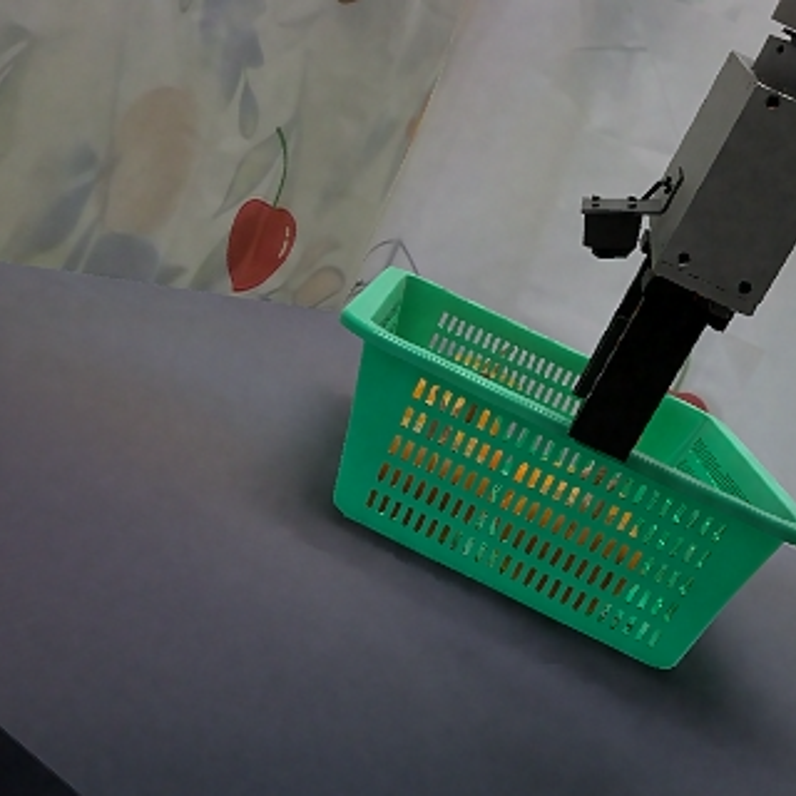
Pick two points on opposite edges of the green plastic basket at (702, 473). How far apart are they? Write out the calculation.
True size ~ 21.8 cm
Edges: (355, 381), (753, 575)
Apparent size = sqrt((753 - 355)**2 + (575 - 381)**2) = 443 px
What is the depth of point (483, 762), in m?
0.50
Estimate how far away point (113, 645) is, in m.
0.46
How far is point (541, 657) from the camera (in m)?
0.64
